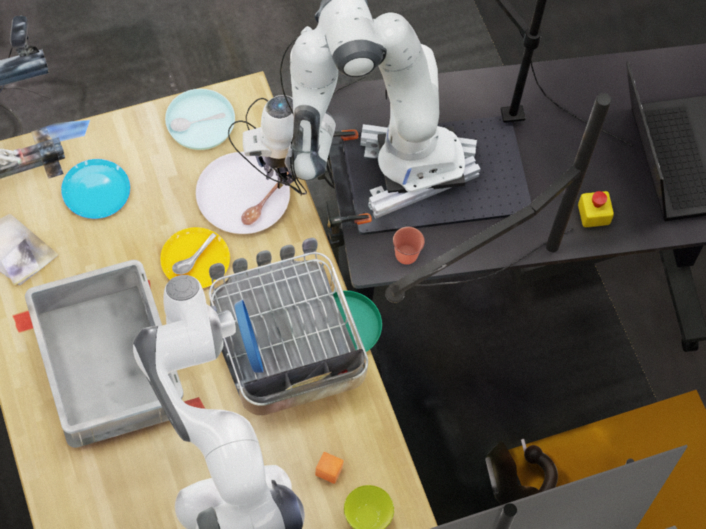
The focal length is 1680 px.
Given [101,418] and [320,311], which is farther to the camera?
[320,311]

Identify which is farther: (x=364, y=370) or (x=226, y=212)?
(x=226, y=212)

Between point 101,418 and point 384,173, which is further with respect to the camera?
point 384,173

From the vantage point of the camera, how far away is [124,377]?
13.596 feet

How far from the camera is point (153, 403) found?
3992mm

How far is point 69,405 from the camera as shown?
4.104m

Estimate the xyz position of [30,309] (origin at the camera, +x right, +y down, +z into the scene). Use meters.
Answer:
(-0.784, 0.110, 4.083)

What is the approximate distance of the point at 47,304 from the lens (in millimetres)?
4176

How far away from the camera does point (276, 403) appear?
4016 mm

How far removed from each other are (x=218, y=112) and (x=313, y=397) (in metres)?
0.888

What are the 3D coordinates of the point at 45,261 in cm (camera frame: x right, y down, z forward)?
(-78.2, -0.8, 427.2)

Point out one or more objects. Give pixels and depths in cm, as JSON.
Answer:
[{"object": "light turquoise plate", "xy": [203, 138], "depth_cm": 446.0}, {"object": "wooden spoon", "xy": [254, 213], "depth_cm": 436.1}, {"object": "stop button", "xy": [589, 204], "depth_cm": 430.6}]

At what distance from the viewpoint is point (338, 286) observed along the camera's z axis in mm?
4195

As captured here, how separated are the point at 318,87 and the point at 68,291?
0.844 meters

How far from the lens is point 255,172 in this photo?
442.1cm

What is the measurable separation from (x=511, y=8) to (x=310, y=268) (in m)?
0.826

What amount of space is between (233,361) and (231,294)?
17.4 centimetres

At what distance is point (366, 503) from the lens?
4.030 meters
